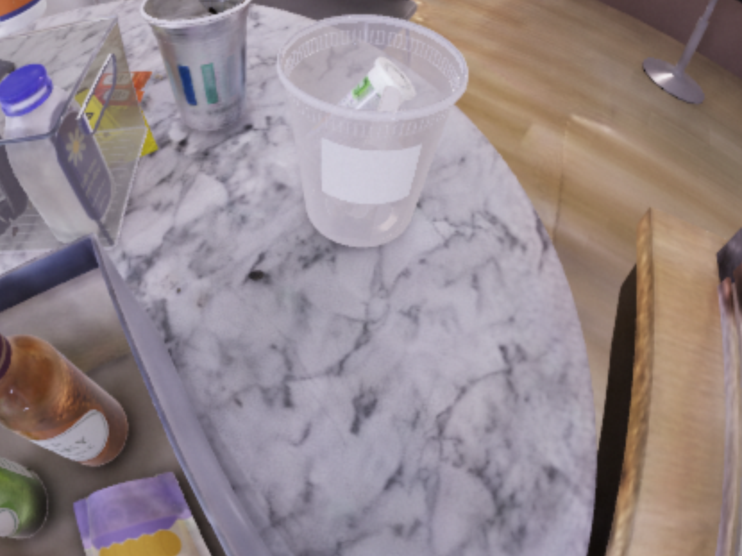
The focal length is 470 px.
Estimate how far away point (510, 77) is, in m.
1.844
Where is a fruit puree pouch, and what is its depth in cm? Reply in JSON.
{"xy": [122, 524], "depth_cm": 19.6}
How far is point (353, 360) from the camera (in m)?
0.301
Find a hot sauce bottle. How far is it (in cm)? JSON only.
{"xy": [31, 374], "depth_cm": 16.6}
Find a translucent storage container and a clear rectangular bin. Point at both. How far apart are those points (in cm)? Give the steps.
Translucent storage container: at (369, 156), depth ≈ 26.6 cm
Clear rectangular bin: at (6, 179), depth ≈ 25.4 cm
Offset in the image plane ≈ 24.7 cm
Depth offset = 26.6 - 25.4 = 1.2 cm
Total distance = sqrt(offset in the image plane^2 + depth offset^2) = sqrt(24.7^2 + 1.2^2) = 24.7 cm
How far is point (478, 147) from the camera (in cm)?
43.3
